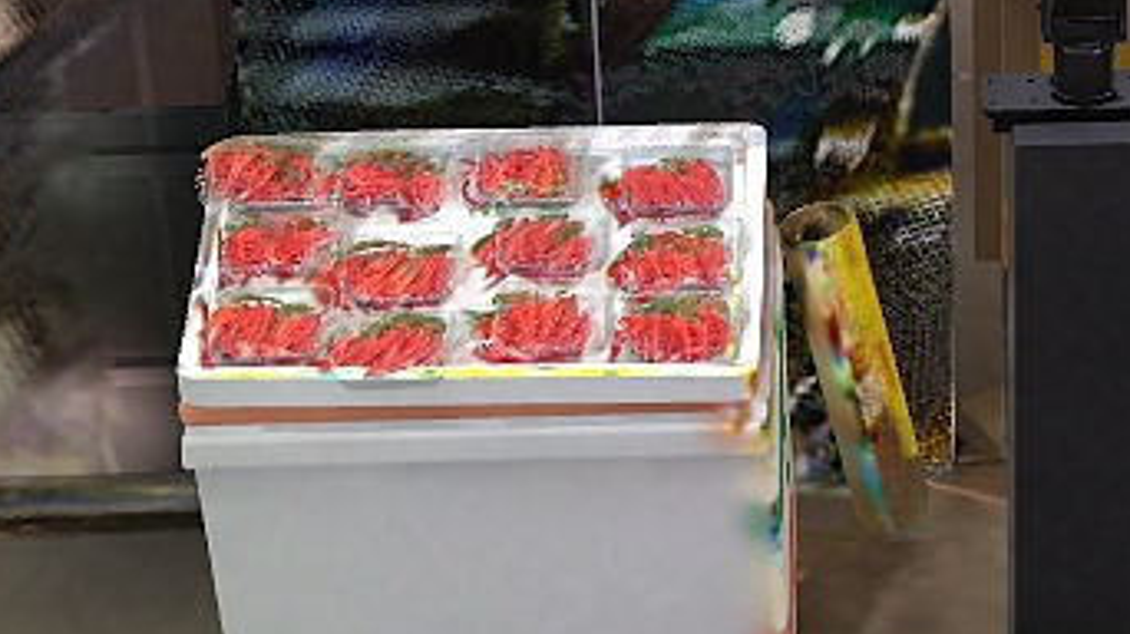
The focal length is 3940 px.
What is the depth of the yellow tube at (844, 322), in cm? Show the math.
Actual size ≈ 40.1 cm
Edge pixels: (812, 205), (901, 531)
Size in pixels = √((901 - 812)² + (531 - 205)²) = 338 px
Distance = focal length · actual size / size in pixels = 3940 · 40.1 / 338 = 467.4 cm
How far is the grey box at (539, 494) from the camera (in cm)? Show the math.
Actual size ≈ 60.8 cm
Edge pixels: (201, 512), (792, 481)
Size in pixels = √((792 - 201)² + (512 - 481)²) = 592 px
Distance = focal length · actual size / size in pixels = 3940 · 60.8 / 592 = 404.6 cm
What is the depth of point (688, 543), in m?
4.050
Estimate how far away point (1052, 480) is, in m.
4.031
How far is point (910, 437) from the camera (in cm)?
446.1
